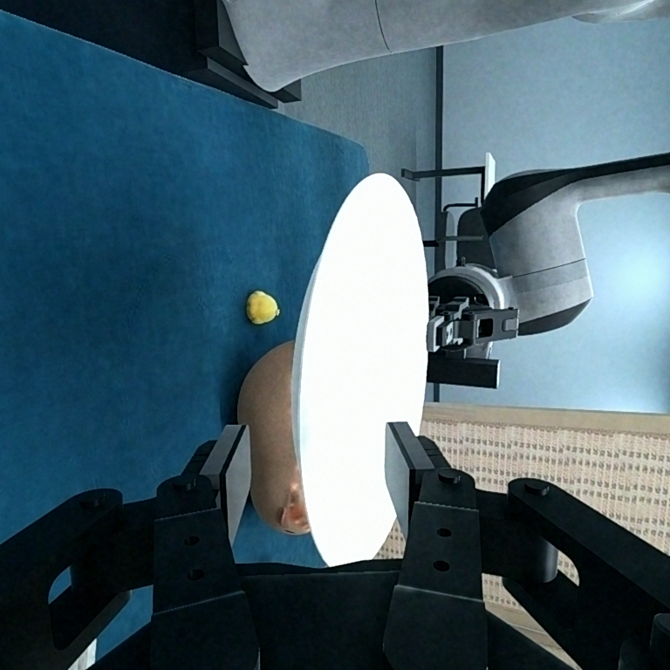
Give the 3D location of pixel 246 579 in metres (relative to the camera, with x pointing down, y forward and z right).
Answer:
(0.041, 0.078, -0.015)

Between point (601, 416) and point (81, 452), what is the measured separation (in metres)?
0.898

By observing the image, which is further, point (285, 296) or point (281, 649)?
point (285, 296)

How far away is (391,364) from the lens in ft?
1.038

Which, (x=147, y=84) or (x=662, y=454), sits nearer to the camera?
(x=147, y=84)

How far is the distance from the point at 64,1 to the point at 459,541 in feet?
2.116

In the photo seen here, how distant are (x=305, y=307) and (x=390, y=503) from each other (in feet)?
0.501

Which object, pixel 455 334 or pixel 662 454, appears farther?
pixel 662 454

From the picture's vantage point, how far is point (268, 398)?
1.485 ft

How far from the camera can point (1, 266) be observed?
0.276 meters

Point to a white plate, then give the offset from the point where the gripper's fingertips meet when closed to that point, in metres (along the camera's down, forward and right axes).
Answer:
(363, 285), offset (-0.066, 0.106, 0.021)

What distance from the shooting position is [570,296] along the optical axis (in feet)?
1.661

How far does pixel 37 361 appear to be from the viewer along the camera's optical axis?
0.983 ft

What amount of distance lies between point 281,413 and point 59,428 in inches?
7.43

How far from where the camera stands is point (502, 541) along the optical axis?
0.339 ft

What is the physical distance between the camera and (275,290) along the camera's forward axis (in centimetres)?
58.4

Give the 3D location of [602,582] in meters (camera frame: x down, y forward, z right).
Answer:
(0.043, 0.082, 0.047)

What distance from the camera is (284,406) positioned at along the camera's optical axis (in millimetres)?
447
